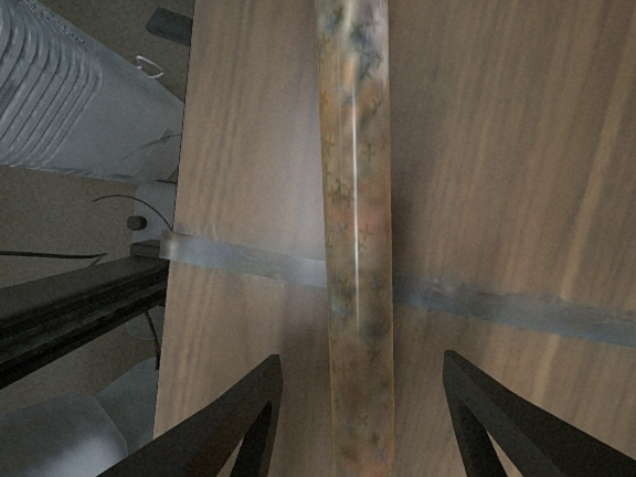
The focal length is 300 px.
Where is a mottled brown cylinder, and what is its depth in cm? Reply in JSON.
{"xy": [353, 110], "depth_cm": 12.6}
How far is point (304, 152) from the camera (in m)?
0.160
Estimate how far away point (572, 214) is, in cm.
16.3
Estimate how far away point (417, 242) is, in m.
0.166
